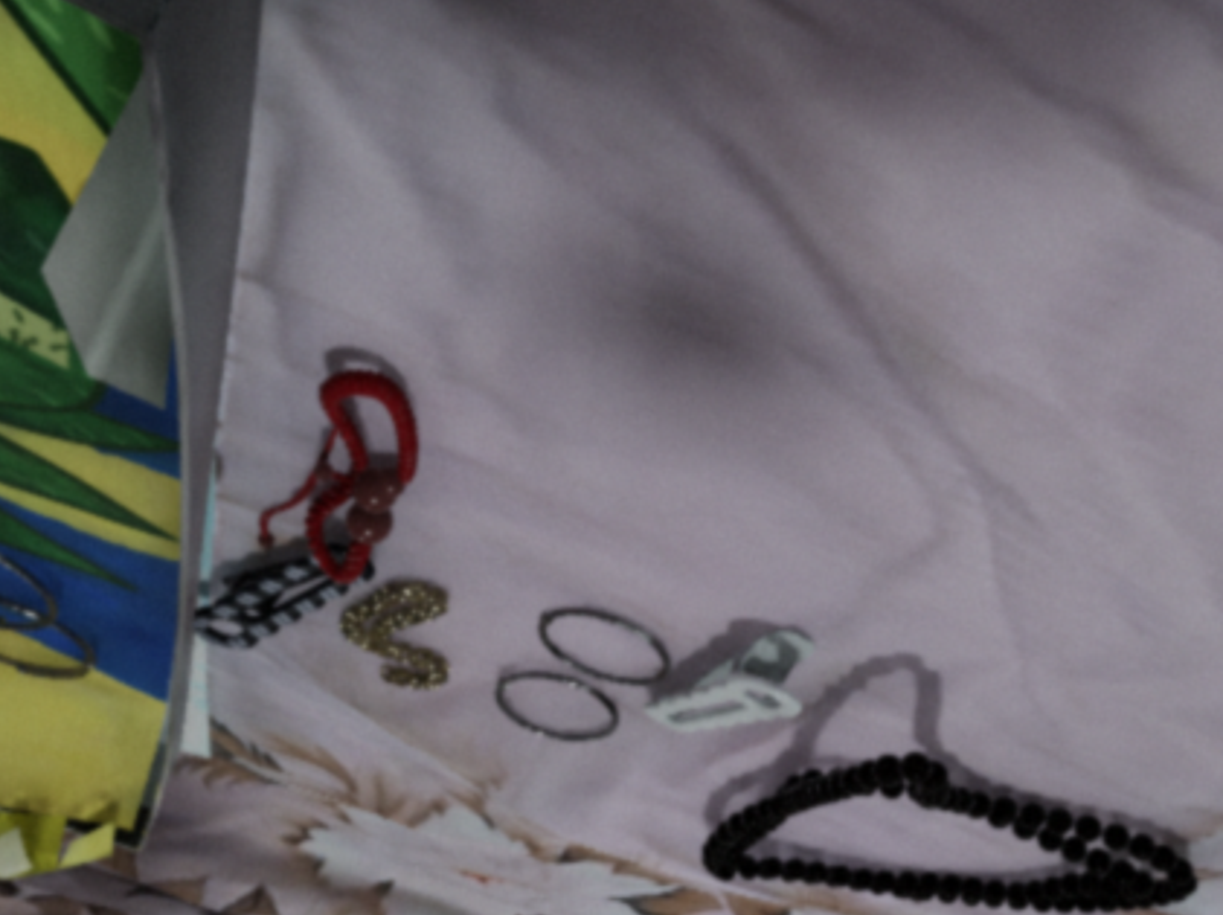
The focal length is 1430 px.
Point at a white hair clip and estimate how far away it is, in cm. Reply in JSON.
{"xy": [779, 649], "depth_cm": 29.3}
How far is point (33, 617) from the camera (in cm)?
34.9
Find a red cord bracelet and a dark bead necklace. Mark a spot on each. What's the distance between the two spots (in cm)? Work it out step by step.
Red cord bracelet: pixel (373, 524), depth ≈ 27.1 cm
Dark bead necklace: pixel (1128, 884), depth ≈ 32.8 cm
Offset across the image ≈ 17.9 cm
Depth offset = 32.8 - 27.1 = 5.7 cm
Total distance = √(offset across the image² + depth offset²) = √(17.9² + 5.7²) = 18.8 cm
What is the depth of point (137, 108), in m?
0.155
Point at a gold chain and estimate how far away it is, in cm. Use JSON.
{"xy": [434, 678], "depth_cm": 34.8}
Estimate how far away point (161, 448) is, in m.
0.263
